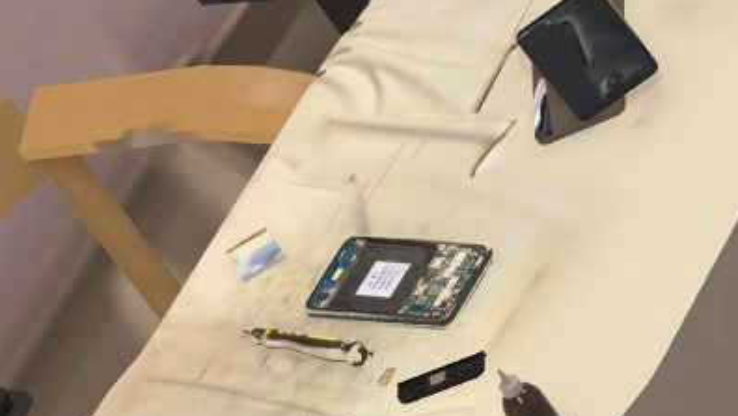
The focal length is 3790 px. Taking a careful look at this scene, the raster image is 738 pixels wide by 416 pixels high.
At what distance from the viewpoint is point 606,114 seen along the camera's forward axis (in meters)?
2.675

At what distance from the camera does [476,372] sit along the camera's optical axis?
100.67 inches

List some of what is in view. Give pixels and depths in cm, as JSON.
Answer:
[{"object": "dark brown phone", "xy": [558, 125], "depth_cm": 269.1}, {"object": "disassembled phone", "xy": [422, 295], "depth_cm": 263.9}, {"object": "black phone", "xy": [573, 47], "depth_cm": 273.2}]

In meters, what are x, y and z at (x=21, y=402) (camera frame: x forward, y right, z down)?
(2.807, -0.258, 0.144)

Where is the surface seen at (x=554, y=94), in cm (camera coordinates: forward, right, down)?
(271.9, 13.2, -8.1)

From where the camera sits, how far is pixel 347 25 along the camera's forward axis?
10.375 ft

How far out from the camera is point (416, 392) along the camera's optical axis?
2.579 metres

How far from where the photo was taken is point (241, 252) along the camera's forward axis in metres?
2.791

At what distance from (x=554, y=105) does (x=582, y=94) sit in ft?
0.098

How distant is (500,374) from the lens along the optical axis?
2.432 metres

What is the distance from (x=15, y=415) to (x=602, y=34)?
0.517 m

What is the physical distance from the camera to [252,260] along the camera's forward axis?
277.7 centimetres

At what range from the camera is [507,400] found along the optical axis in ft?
8.017
